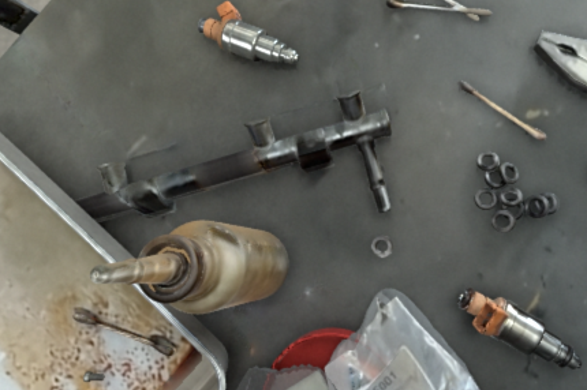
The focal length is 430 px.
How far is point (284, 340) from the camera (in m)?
0.29
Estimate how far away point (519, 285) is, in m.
0.27
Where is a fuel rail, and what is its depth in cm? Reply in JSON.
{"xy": [272, 153], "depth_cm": 28.4}
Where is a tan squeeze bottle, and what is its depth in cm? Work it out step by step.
Position in the image: (249, 251)
Edges: (229, 225), (229, 306)
Size in pixels = 306 - 225 = 81 px
Actual size ~ 4.2 cm
Depth = focal length * actual size / size in pixels = 430 * 4.2 / 81 = 22.3 cm
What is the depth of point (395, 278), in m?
0.28
